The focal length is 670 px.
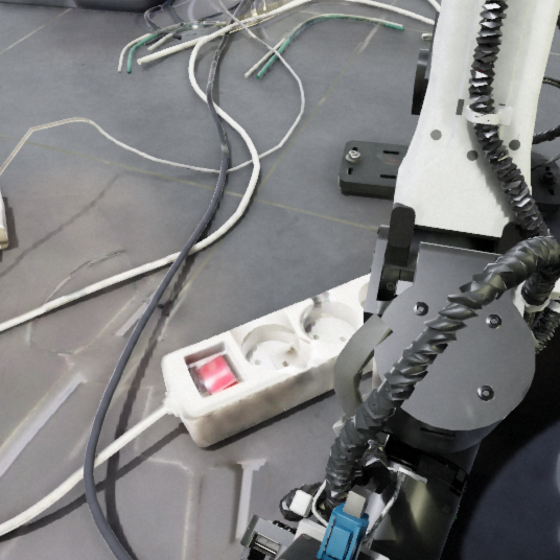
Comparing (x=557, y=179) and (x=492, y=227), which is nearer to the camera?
(x=492, y=227)

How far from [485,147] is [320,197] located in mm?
337

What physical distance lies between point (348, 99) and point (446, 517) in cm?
54.1

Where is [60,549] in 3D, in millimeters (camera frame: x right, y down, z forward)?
(-125, 153, 386)

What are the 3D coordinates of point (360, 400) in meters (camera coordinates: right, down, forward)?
(0.030, 0.045, 0.251)

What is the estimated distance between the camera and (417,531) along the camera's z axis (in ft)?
0.932

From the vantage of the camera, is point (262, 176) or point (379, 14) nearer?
point (262, 176)

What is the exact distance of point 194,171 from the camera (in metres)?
0.646

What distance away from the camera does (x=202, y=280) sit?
0.539 metres

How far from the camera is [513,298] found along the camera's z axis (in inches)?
9.87

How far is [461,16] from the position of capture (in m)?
0.269

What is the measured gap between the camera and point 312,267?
54.8 centimetres

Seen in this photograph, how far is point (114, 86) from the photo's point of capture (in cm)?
76.7

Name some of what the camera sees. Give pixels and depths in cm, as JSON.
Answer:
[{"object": "white power strip", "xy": [235, 399], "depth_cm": 41.2}]

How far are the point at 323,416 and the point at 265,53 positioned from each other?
0.529 m

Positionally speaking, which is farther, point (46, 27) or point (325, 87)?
point (46, 27)

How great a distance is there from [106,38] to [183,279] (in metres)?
0.464

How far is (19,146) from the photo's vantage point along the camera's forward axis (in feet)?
1.731
